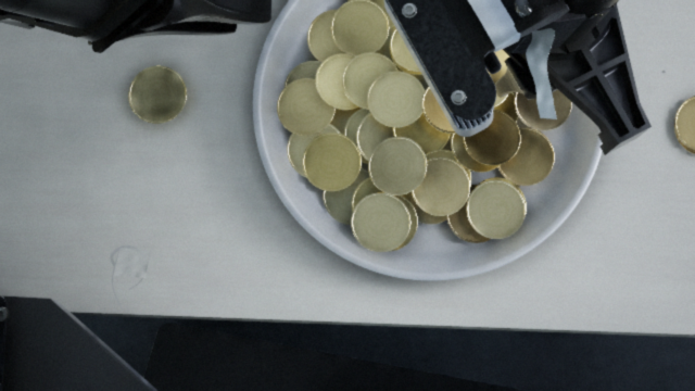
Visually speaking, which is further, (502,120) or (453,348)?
(453,348)

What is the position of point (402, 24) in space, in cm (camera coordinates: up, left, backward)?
(7.6, -2.4, -61.5)

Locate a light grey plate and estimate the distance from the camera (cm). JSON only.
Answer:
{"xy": [572, 150], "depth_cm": 79.7}

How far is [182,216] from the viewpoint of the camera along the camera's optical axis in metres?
0.799

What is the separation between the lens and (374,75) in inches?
31.47

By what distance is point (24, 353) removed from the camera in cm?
76.8

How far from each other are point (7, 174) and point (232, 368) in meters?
0.691

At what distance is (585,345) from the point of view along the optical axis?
5.021ft

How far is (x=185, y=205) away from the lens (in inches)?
31.49

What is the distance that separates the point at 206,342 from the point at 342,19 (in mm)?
724

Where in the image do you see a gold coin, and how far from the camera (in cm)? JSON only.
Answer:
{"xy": [522, 173], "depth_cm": 79.5}

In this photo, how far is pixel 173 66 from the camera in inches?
31.94

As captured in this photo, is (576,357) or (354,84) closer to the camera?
(354,84)

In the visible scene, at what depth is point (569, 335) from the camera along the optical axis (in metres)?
1.532

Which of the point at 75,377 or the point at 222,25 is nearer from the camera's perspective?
the point at 222,25

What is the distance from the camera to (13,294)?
2.605 ft

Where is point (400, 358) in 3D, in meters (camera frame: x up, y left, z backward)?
(-0.180, -0.058, -1.531)

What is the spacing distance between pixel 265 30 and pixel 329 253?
13.6cm

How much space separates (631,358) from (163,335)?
0.510 metres
